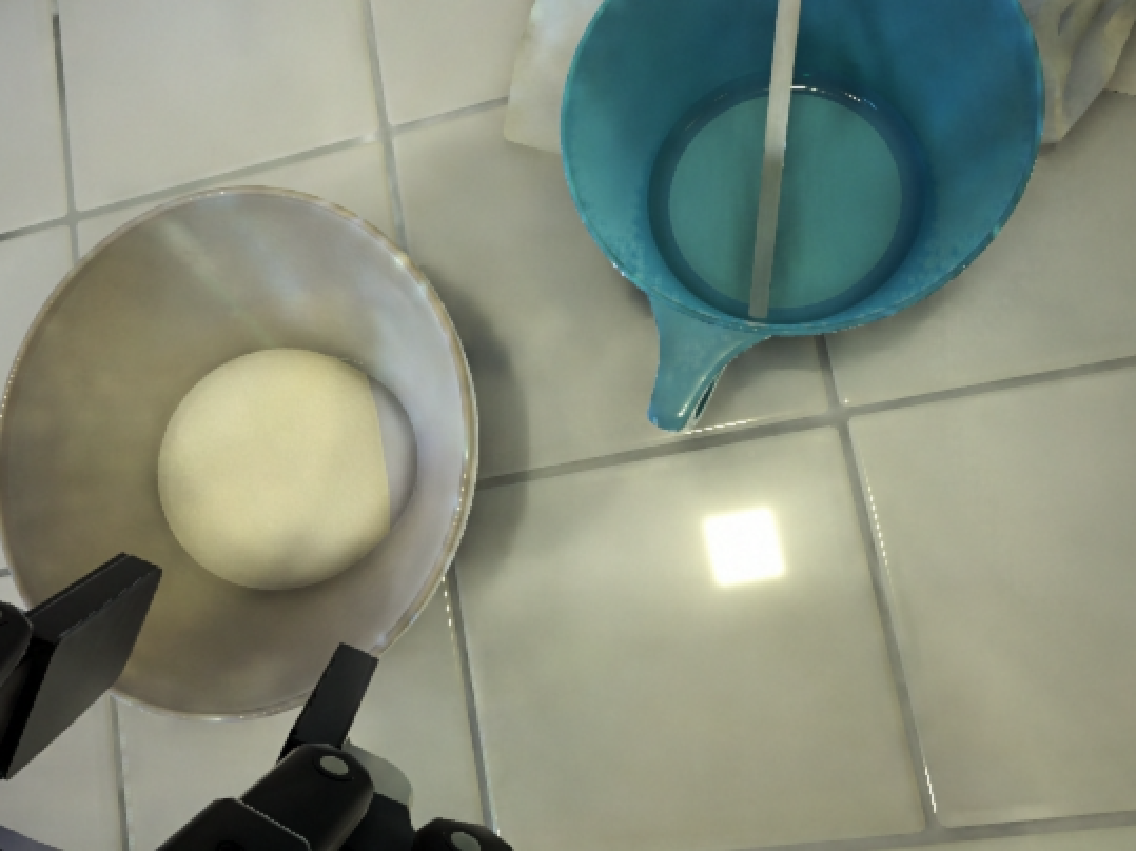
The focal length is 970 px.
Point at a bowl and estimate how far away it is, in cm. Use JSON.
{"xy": [79, 434], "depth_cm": 26.0}
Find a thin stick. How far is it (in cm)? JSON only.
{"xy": [780, 125], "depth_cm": 22.9}
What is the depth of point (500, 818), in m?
0.261
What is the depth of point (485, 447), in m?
0.276
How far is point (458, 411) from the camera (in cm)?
24.1
